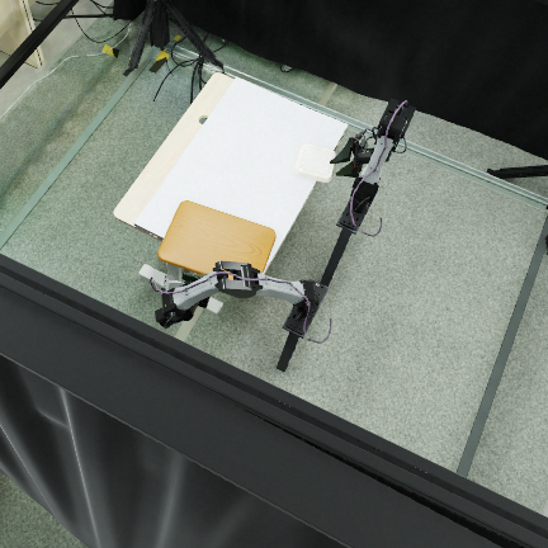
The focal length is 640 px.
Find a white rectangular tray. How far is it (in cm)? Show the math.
Pixel: (308, 157)
Edge pixels: (297, 158), (334, 167)
Apparent size = √((334 − 297)² + (167 − 158)²) = 38 px
Real size ≈ 14.9 cm
Depth = focal length × real size / apparent size = 640 × 14.9 / 38 = 250.9 cm
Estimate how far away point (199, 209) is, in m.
2.339
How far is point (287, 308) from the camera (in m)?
2.925
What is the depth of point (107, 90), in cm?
341.1
